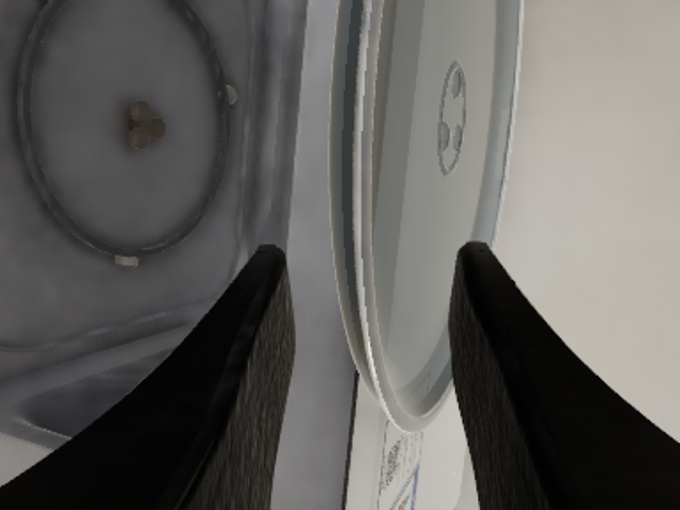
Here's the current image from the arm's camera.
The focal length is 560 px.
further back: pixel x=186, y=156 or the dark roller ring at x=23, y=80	pixel x=186, y=156
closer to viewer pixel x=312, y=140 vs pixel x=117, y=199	pixel x=312, y=140
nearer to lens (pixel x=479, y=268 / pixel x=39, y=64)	pixel x=479, y=268
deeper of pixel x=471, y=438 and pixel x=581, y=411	pixel x=471, y=438
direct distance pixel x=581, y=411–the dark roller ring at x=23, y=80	12 inches
